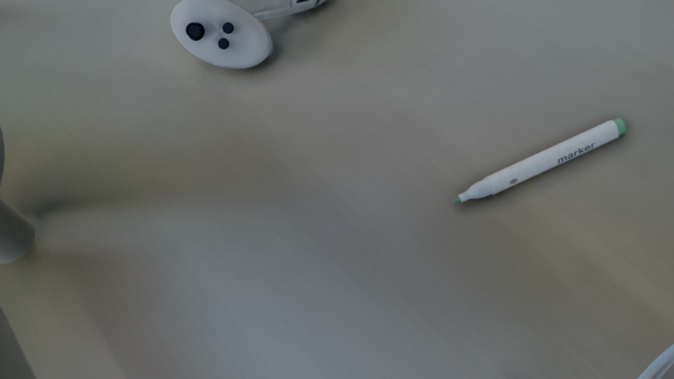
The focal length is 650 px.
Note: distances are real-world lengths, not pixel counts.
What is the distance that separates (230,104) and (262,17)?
0.07m

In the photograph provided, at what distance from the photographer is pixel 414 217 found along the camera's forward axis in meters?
0.42

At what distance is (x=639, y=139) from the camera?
41.6 centimetres

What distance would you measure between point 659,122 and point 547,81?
0.08 metres

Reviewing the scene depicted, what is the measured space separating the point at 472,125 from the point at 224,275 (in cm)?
19.5

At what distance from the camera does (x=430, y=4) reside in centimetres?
51.7

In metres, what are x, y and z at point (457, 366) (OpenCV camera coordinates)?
(0.068, 0.099, 0.367)

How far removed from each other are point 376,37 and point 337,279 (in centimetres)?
20.5

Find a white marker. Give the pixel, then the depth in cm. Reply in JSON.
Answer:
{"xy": [510, 179], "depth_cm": 41.1}

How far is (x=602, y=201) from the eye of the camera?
40.0cm

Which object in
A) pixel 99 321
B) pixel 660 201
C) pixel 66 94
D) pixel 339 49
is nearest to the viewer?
pixel 660 201

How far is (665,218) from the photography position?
38.6 centimetres

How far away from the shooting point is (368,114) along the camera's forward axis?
473 millimetres

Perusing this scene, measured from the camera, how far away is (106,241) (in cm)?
46.5

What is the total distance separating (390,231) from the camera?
1.379 feet

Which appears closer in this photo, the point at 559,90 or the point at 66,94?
the point at 559,90

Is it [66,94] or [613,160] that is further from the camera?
[66,94]

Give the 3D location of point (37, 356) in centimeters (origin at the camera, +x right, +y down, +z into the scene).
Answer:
(-19.6, 10.9, 42.8)
